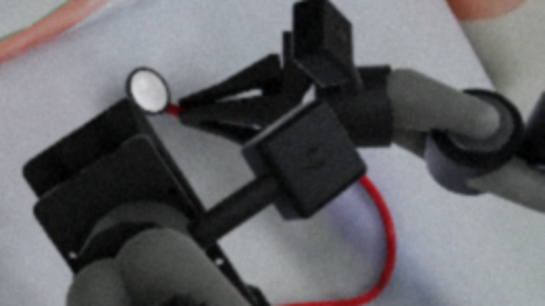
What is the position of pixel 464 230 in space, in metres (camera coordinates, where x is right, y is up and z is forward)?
(0.175, -0.071, 0.917)

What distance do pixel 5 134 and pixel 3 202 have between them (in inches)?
1.87

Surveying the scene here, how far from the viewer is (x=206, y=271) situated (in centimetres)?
37.1

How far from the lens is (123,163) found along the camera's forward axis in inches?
17.34

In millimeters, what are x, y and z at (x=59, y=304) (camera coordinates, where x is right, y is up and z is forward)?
(-136, -97, 604)

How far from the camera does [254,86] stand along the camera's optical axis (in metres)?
0.67

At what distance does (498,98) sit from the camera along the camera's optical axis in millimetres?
650

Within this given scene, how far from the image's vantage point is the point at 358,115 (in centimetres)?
65.3

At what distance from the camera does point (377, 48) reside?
3.001ft

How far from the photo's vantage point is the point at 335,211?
2.649 ft

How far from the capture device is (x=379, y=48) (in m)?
0.92

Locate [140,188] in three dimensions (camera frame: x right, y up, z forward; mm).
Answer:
(-61, -16, 443)

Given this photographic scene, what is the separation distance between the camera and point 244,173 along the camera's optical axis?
751mm
